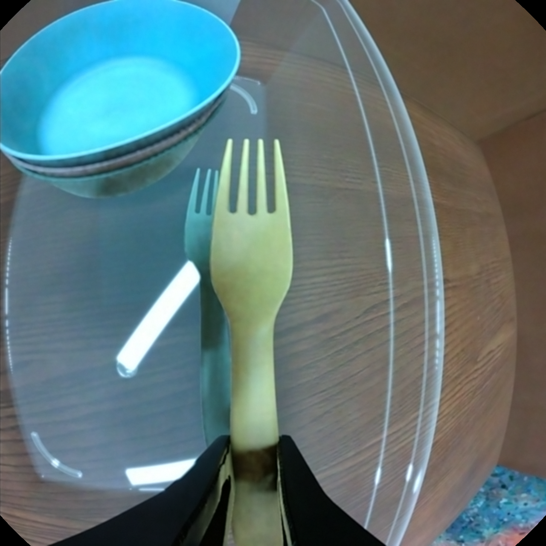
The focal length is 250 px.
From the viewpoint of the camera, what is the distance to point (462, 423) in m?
0.229

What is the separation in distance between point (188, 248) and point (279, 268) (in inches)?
2.53

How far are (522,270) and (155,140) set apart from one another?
0.616m

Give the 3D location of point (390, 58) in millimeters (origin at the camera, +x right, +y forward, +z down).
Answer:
(140, 198, -254)

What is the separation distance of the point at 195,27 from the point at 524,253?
0.613 m

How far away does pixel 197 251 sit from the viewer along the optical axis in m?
0.125

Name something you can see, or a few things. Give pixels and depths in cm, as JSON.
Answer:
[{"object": "yellow fork", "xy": [242, 242], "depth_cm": 7.8}]

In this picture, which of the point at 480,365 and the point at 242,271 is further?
the point at 480,365

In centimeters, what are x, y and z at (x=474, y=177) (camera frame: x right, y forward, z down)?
(35.0, 31.4, -16.6)

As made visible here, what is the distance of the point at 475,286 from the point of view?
25.7 cm

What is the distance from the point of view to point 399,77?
0.229 m

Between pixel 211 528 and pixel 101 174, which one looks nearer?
pixel 211 528

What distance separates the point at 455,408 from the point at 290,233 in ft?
1.041

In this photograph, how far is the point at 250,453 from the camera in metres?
0.062

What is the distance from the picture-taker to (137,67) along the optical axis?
10.3 cm

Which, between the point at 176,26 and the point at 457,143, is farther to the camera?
the point at 457,143

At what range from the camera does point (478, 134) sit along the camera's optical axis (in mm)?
344

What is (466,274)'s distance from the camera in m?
0.247
